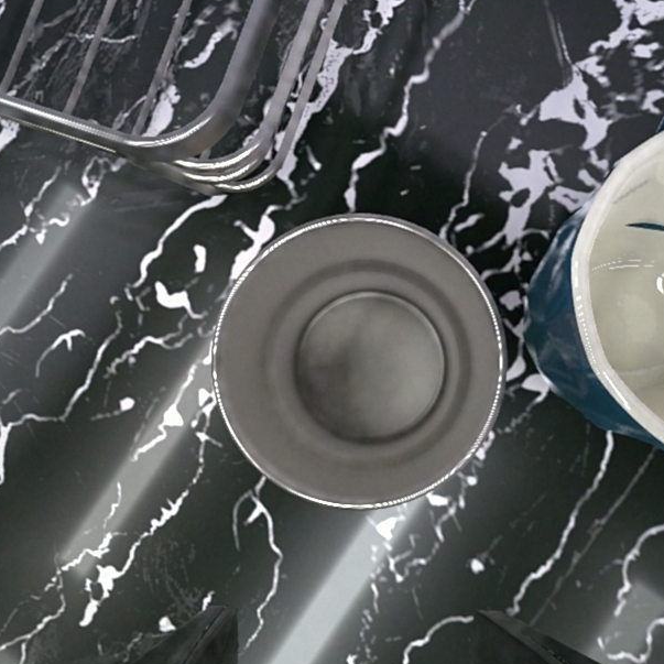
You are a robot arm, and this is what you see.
<question>What's the z-distance of the spot at (543,648) from the camera?
A) 0.03 m
B) 0.07 m
C) 0.04 m
D) 0.02 m</question>
<answer>B</answer>
<question>What's the camera's distance to the spot at (191,468)?
A) 0.16 m
B) 0.11 m
C) 0.37 m
D) 0.24 m</question>
<answer>D</answer>
<question>How far back from the lens is the silver wire dish rack at (202,176)?
A) 0.19 m
B) 0.11 m</question>
<answer>A</answer>
<question>Now determine: the spot at (453,295) or the spot at (127,315), which is farther from the camera?
A) the spot at (127,315)
B) the spot at (453,295)</question>
<answer>A</answer>
<question>Camera-to-spot at (610,341) range?
A) 0.31 m
B) 0.22 m</question>
<answer>B</answer>
<question>From the camera, how far is the spot at (452,370)?
A) 0.36 m
B) 0.22 m
C) 0.58 m
D) 0.96 m</question>
<answer>B</answer>
<question>Along the viewing direction, how far away is the spot at (261,118)?
A) 0.12 m
B) 0.06 m
C) 0.25 m
D) 0.03 m</question>
<answer>C</answer>
